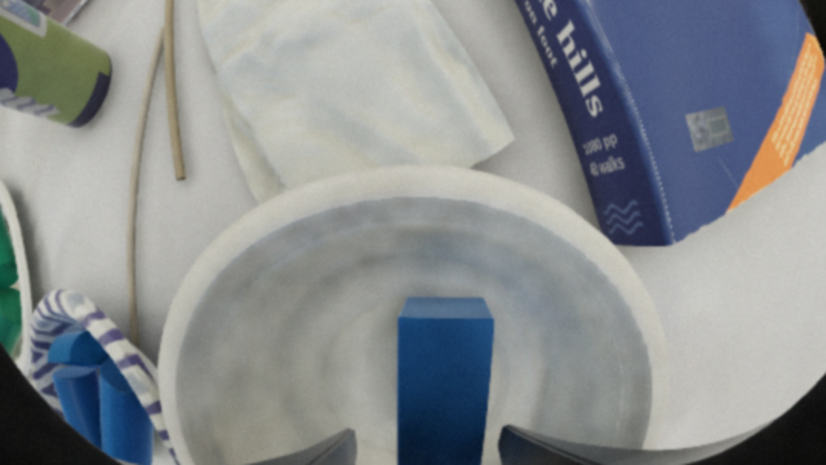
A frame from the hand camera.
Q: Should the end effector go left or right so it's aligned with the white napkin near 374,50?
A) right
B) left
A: B
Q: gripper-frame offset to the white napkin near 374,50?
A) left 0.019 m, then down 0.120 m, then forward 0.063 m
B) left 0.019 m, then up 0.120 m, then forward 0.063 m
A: B
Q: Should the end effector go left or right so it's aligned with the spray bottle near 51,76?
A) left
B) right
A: A
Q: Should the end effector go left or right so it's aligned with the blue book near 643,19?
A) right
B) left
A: A
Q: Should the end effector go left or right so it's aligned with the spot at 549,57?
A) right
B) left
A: A
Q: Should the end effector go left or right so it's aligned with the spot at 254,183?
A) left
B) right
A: A
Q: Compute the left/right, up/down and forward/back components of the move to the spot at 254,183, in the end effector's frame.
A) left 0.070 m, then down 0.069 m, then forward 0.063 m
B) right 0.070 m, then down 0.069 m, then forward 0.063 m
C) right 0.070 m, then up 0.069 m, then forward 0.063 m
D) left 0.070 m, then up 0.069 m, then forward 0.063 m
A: D
